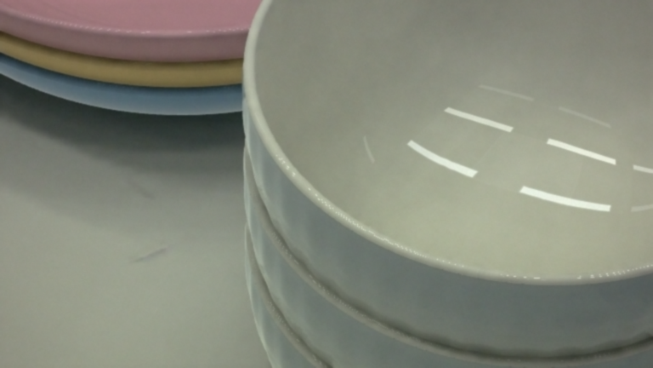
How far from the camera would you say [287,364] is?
38.2 centimetres

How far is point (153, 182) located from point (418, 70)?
107 millimetres

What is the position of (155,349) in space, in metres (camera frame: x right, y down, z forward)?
(-0.045, 0.043, 0.455)

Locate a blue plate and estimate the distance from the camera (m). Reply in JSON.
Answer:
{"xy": [82, 94], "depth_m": 0.486}

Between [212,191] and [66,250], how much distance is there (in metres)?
0.04

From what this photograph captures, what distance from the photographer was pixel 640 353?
345 mm

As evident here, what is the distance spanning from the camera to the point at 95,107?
51.5cm

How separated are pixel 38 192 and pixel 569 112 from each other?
0.16m

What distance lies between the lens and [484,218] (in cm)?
40.9

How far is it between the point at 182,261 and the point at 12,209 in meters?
0.05

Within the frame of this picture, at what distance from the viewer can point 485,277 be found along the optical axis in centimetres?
32.3

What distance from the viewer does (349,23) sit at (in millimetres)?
407

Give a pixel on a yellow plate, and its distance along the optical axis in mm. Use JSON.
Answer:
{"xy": [231, 71], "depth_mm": 474}

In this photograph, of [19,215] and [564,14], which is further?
[19,215]

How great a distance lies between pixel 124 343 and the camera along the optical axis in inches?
17.95

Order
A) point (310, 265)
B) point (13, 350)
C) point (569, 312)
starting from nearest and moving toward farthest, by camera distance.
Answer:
1. point (569, 312)
2. point (310, 265)
3. point (13, 350)

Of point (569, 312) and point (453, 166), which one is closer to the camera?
point (569, 312)

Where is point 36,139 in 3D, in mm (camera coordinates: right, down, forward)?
(-84, -13, 505)

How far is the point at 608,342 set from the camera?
34.1cm
